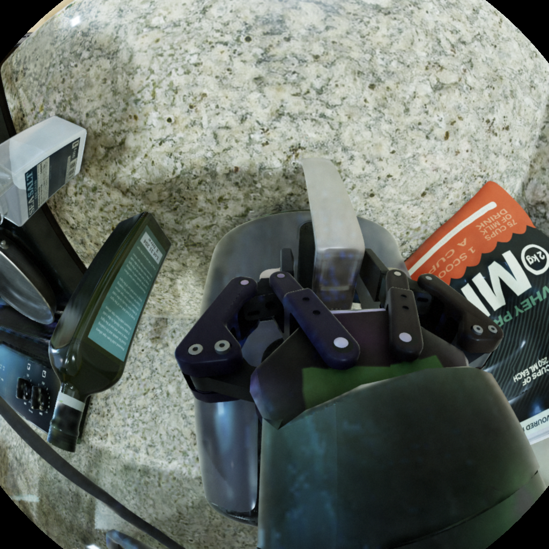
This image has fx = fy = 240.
Input: Give me the range from the camera to the dark frying pan located at column 26, row 275.
a: 25 cm
b: 98 cm
c: 49 cm
Output: a
Input: Estimate depth: pixel column 253, row 167.
a: 40 cm
b: 25 cm
Output: b
Input: Between the dark green oil bottle located at column 126, row 264 and pixel column 355, row 422, which is further from where the shot was taken?
a: the dark green oil bottle located at column 126, row 264
b: pixel column 355, row 422
Output: a
Input: What's the distance from my viewpoint to the translucent container located at column 46, row 169?
a: 15 cm
b: 10 cm
c: 6 cm
d: 4 cm
Output: a
Input: I need to know which is nearer the camera, pixel column 415, row 128 or pixel column 164, row 481.
a: pixel column 415, row 128
b: pixel column 164, row 481
Output: a
Input: Pixel column 164, row 481 is how far from the dark frying pan located at column 26, row 275?
a: 25 cm
b: 72 cm
c: 42 cm
d: 15 cm
Output: c
